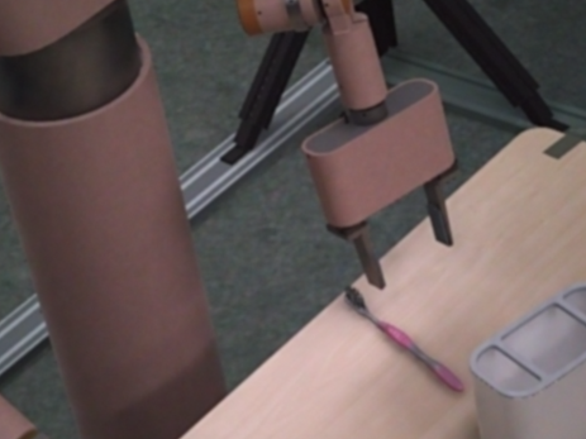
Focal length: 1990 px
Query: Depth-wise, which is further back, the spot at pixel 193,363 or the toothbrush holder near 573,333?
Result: The spot at pixel 193,363
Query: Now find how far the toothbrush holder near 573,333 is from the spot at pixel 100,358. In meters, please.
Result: 0.53 m
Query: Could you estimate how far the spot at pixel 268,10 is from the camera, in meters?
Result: 1.80 m
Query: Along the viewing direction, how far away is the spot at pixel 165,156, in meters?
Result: 2.00 m
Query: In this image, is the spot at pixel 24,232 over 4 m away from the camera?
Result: No
